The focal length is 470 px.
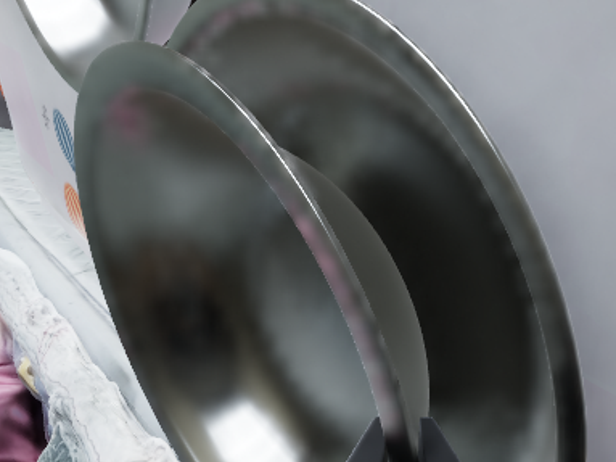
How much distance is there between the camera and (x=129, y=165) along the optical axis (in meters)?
0.166

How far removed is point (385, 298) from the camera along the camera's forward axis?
98 mm

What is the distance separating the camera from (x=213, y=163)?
164mm

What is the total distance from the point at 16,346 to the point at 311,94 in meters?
0.765

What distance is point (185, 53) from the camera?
0.156m

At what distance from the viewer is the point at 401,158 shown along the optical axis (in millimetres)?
135

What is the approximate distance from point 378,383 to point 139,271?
139mm

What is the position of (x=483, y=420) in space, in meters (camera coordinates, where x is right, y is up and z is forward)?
(0.053, -0.057, 0.126)

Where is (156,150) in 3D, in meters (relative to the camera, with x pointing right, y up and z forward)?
(-0.040, 0.021, 0.159)

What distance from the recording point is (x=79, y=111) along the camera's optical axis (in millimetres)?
155

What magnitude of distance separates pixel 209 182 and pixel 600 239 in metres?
0.124

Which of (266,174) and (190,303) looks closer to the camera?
(266,174)

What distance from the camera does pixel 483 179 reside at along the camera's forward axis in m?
0.077

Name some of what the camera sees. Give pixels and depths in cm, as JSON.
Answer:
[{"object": "steel bowl", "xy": [274, 330], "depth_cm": 19.1}]

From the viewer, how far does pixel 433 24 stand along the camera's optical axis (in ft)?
0.395

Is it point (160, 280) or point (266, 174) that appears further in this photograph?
point (160, 280)

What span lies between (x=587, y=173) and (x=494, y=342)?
1.98 inches
